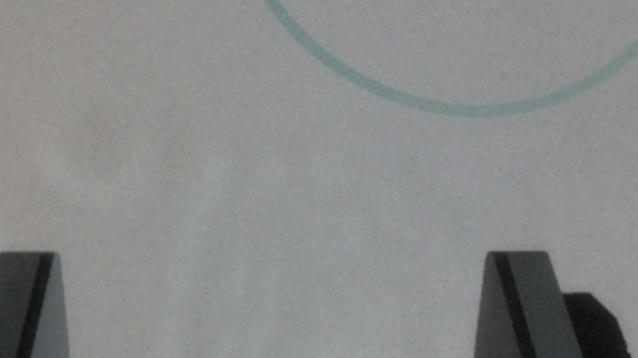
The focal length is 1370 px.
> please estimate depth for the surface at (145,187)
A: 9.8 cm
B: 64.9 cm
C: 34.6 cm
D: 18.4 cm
C
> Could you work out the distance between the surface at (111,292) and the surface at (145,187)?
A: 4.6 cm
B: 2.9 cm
B
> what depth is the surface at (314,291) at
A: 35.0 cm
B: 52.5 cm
A
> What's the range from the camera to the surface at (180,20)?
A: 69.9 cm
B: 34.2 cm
B
